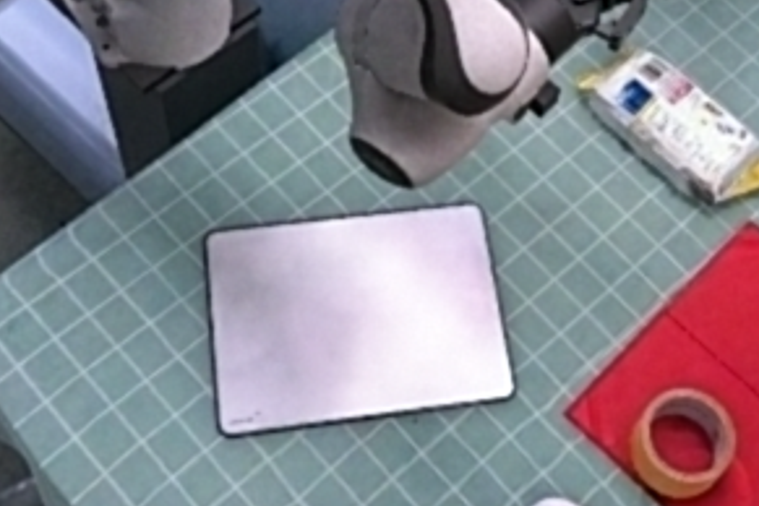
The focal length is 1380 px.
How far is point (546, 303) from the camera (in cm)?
146.5
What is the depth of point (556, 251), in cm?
149.9
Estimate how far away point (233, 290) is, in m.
1.43
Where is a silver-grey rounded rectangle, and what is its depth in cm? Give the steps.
Pixel: (442, 335)
Opposite edges: (208, 335), (500, 299)
Size in pixels = √((500 − 208)² + (335 − 299)²) = 294 px
Real size ≈ 30.2 cm
Distance from the camera = focal length × real size / size in pixels = 1380 × 30.2 / 294 = 141.8 cm
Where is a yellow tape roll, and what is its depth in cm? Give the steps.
Pixel: (718, 421)
Opposite edges: (644, 479), (719, 404)
Size in pixels = √((719 − 644)² + (479 − 404)²) = 106 px
Real size ≈ 10.5 cm
Distance from the camera = focal length × real size / size in pixels = 1380 × 10.5 / 106 = 136.7 cm
